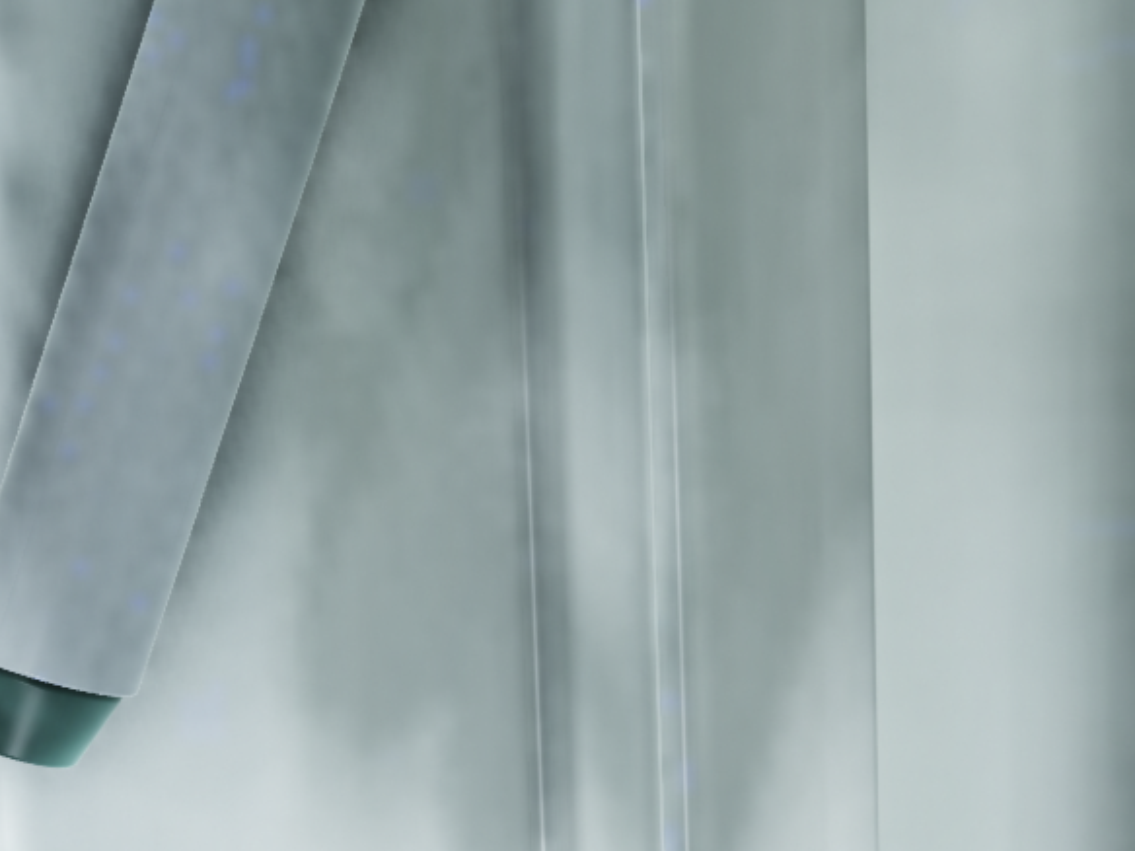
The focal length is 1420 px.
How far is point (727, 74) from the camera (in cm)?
13.4
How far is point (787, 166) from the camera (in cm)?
13.7
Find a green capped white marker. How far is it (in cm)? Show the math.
Pixel: (291, 4)
Edge pixels: (85, 219), (274, 279)
Apparent size = √((274 − 85)² + (279 − 219)²) = 198 px
True size ≈ 1.8 cm
Depth = focal length × true size ÷ apparent size = 1420 × 1.8 ÷ 198 = 12.9 cm
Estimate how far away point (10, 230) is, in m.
0.138
